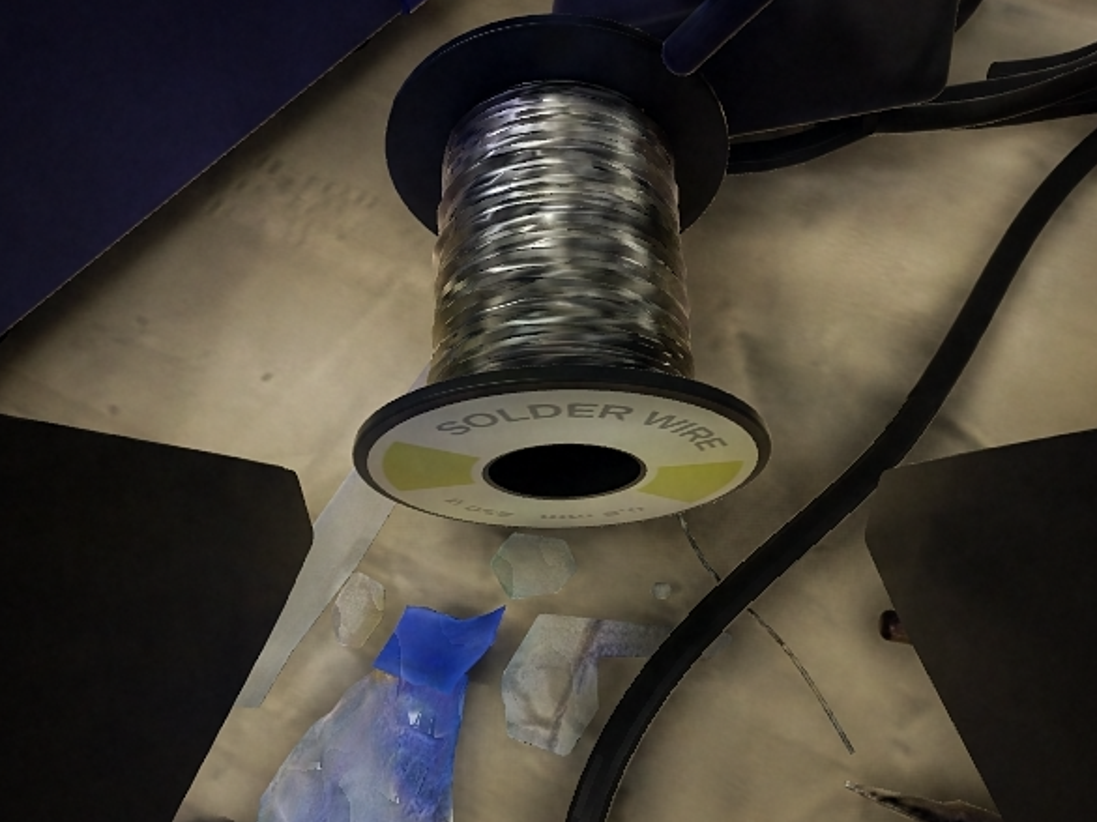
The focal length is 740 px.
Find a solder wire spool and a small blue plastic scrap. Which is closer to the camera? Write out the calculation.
Solder wire spool: pixel (555, 384), depth ≈ 7.7 cm
Small blue plastic scrap: pixel (388, 789), depth ≈ 10.6 cm
Comparison: 7.7 < 10.6
Closer: solder wire spool
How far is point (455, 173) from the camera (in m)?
0.108
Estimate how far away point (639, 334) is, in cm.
9.3
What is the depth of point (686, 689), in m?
0.117
